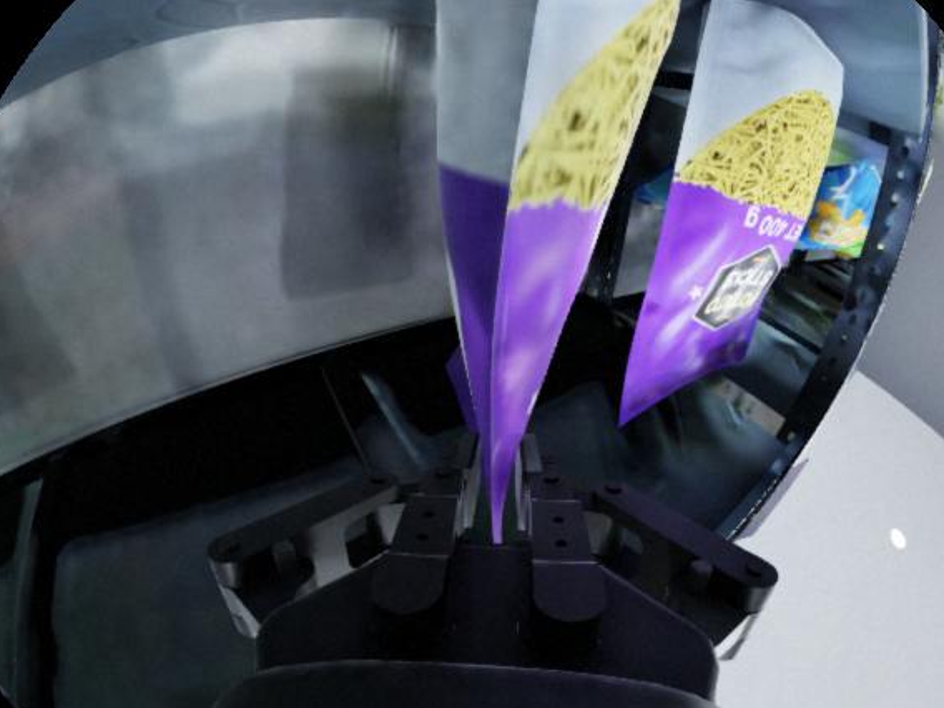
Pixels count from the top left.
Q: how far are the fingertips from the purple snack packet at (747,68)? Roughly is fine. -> Approximately 24 centimeters.
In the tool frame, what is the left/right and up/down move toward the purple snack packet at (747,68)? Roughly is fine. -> 13 centimeters right / 20 centimeters up.
